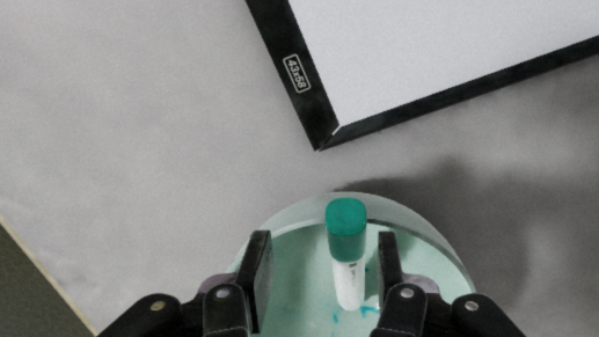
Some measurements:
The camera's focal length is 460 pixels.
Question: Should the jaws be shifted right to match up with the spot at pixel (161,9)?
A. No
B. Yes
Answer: A. No

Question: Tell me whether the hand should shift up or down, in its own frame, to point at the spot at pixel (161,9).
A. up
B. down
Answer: A. up

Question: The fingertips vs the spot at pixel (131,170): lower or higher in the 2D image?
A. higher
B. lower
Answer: B. lower

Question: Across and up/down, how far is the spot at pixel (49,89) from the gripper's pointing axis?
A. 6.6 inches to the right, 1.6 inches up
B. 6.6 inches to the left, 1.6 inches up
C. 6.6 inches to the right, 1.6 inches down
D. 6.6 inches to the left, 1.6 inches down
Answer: B. 6.6 inches to the left, 1.6 inches up

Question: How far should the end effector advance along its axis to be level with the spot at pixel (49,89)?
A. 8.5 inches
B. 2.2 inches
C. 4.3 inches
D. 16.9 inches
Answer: C. 4.3 inches

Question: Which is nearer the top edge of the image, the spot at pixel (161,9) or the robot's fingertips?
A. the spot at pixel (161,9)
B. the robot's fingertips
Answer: A. the spot at pixel (161,9)

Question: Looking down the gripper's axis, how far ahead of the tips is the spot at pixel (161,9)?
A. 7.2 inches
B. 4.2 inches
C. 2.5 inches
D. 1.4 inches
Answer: B. 4.2 inches

